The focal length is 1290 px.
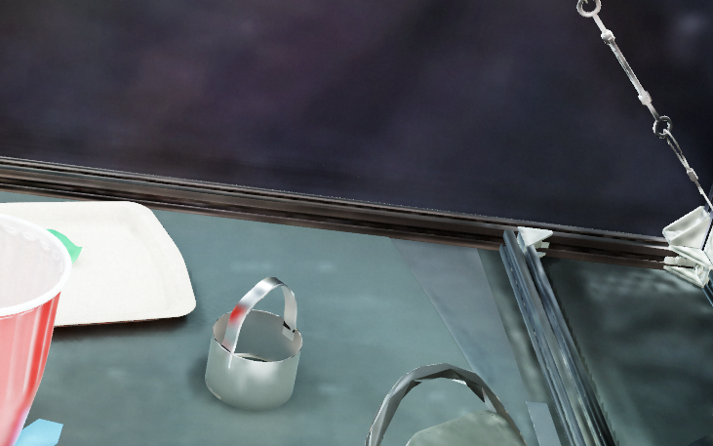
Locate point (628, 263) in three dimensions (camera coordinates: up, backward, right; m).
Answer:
(-0.032, -1.030, 0.217)

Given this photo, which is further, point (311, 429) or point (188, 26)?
point (188, 26)

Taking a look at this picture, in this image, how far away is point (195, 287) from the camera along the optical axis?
0.882 m

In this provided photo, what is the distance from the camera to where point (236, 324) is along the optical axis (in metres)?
0.756

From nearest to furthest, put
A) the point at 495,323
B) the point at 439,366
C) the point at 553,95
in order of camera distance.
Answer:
the point at 439,366, the point at 495,323, the point at 553,95

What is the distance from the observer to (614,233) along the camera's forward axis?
1.033 m

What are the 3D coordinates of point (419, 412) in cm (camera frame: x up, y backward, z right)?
(-11.8, -80.5, 3.9)

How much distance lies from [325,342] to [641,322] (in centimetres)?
25.4

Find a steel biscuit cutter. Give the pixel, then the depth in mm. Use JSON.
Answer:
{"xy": [236, 335], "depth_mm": 756}

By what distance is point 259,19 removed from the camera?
0.929m

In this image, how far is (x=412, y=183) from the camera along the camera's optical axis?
1008 mm

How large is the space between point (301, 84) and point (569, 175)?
225 mm

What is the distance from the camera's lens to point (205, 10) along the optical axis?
922mm

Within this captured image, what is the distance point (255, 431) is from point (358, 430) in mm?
64

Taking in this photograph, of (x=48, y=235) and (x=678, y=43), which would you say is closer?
(x=48, y=235)

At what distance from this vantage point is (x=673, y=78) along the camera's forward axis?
98.3cm

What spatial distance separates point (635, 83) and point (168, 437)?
44.0 centimetres

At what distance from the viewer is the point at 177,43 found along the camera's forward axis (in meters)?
0.932
